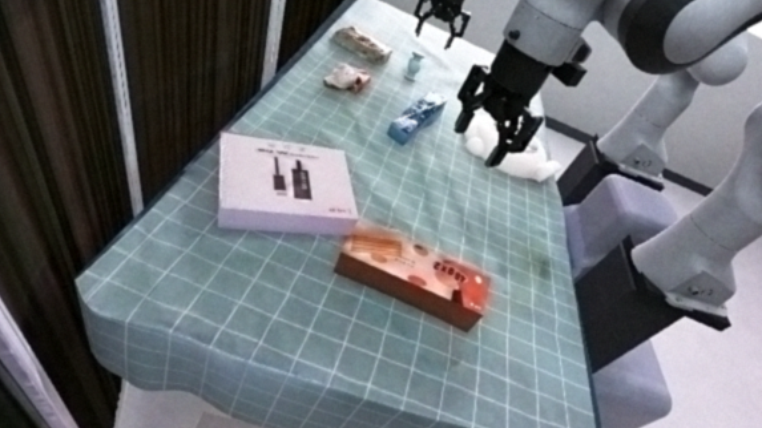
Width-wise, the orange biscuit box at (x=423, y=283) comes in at 8.9 cm.
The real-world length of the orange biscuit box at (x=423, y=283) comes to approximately 21.8 cm.
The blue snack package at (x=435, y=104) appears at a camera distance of 95.6 cm.
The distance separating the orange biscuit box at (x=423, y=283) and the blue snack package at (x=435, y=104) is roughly 54.7 cm.
